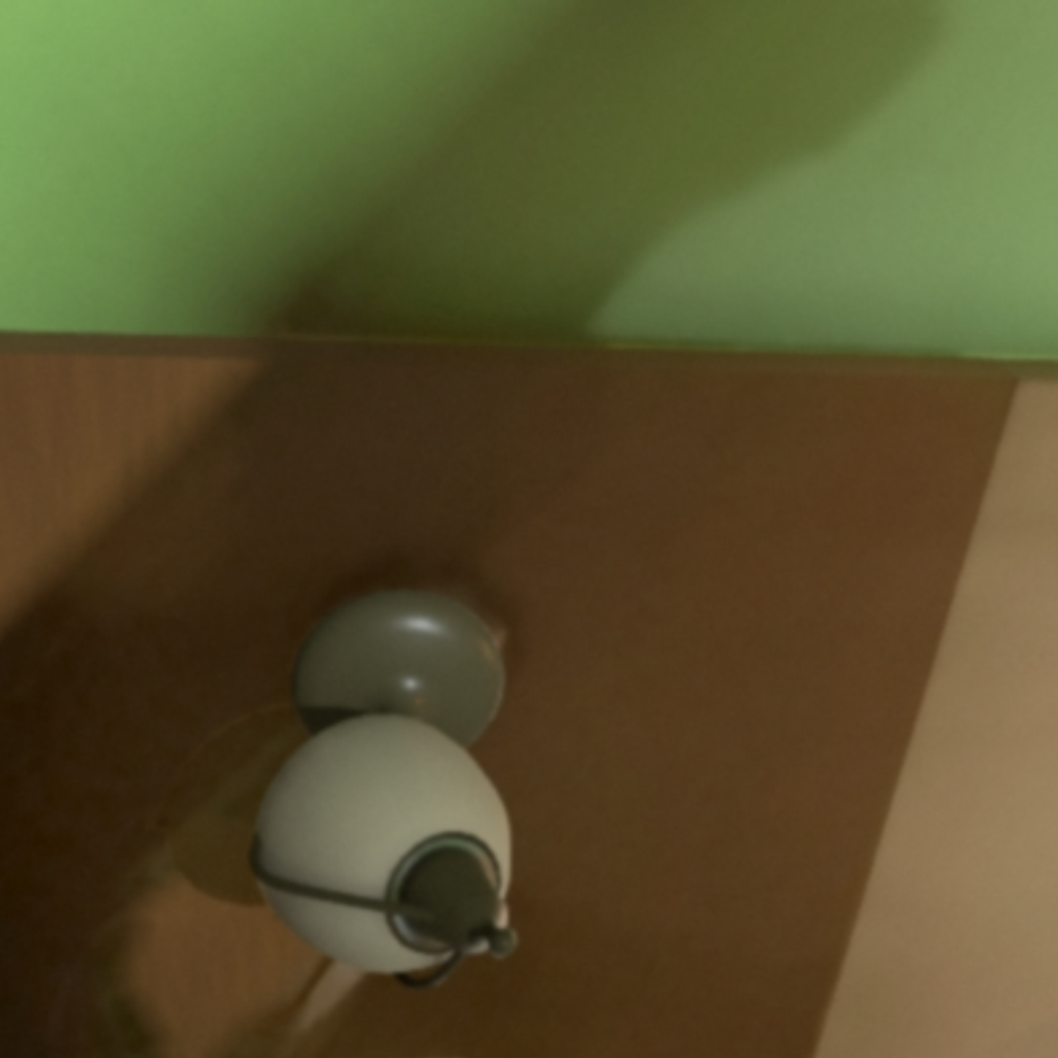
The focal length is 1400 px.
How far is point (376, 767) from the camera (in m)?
0.58
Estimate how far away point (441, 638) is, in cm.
68.1
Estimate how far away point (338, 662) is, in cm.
67.9
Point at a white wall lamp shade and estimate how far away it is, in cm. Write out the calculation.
Position in the image: (403, 881)
Edge pixels: (329, 726), (438, 982)
Apparent span = √((438 − 329)² + (982 − 726)²) = 278 px
Physical span ≈ 12.0 cm
Depth = focal length × physical span ÷ apparent span = 1400 × 12.0 ÷ 278 = 60.4 cm
